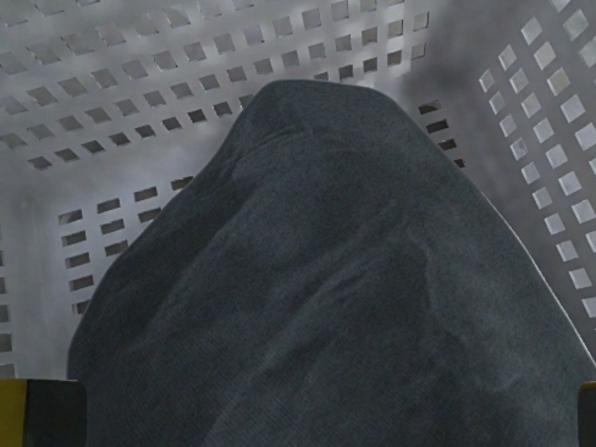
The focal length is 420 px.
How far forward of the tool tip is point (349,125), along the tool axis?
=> 0.045m
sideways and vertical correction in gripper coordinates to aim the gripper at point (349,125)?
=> 0.005m to the right, then 0.068m up
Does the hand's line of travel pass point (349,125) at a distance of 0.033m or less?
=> no
